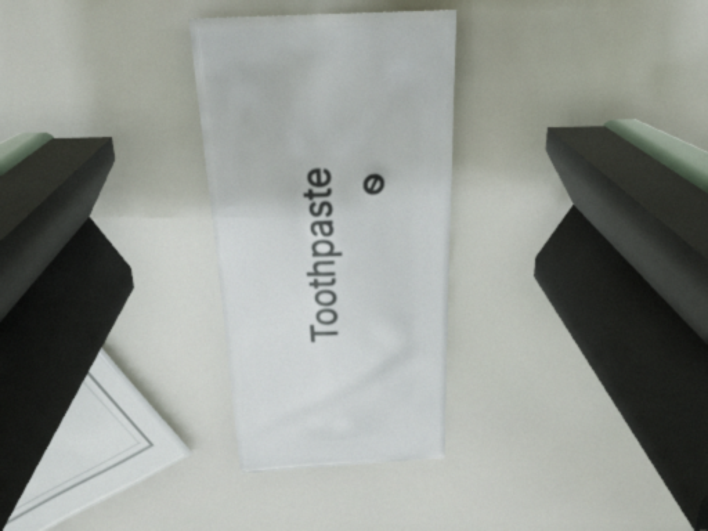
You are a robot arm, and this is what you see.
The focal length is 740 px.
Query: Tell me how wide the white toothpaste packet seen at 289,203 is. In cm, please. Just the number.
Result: 3.9
